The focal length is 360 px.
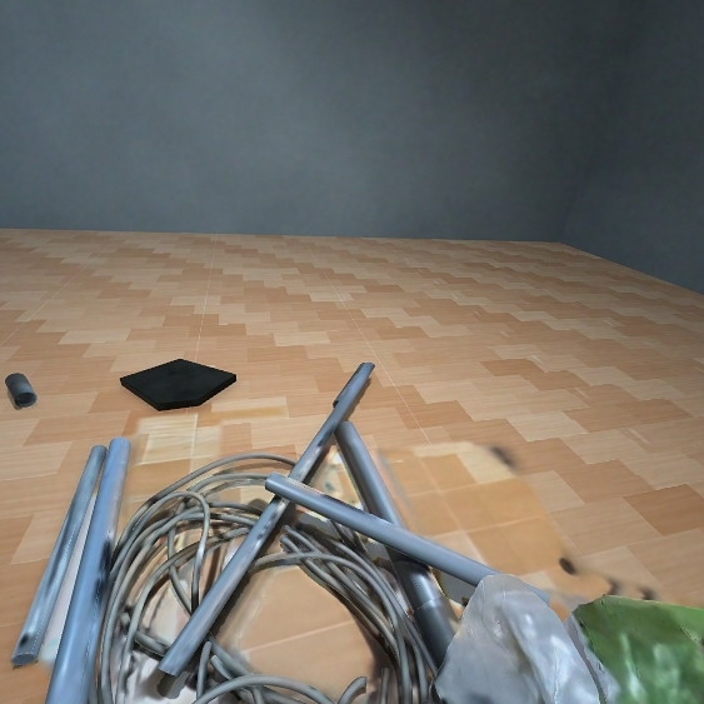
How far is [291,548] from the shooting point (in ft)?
1.550

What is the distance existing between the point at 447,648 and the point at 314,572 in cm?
17.3

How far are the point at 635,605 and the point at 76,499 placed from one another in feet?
2.380

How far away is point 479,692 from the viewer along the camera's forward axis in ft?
1.081

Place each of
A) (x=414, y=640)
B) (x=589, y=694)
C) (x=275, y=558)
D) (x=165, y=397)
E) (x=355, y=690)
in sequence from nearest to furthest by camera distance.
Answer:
(x=589, y=694) < (x=355, y=690) < (x=414, y=640) < (x=275, y=558) < (x=165, y=397)

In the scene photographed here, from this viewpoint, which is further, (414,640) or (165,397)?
(165,397)

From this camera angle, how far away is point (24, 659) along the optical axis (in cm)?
36.2

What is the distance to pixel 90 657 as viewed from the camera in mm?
353

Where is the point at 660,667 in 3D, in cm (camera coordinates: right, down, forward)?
(30.4, 31.4, 34.0)

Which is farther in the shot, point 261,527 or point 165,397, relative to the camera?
point 165,397

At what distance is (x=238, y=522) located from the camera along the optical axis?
0.500m

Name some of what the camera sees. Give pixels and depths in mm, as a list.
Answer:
- thin grey pipe (26, 654): 353 mm
- grey-blue pipe (65, 673): 333 mm
- clear plastic bag (530, 670): 334 mm
- long grey pipe (325, 509): 481 mm
- thick grey pipe (427, 589): 421 mm

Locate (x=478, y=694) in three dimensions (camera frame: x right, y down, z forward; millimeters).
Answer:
(120, 331, 328)

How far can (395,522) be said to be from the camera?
0.498 metres

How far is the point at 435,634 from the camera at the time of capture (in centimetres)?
38.0

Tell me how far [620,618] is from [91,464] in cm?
73.6

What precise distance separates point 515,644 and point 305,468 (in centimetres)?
33.9

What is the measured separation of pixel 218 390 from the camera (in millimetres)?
781
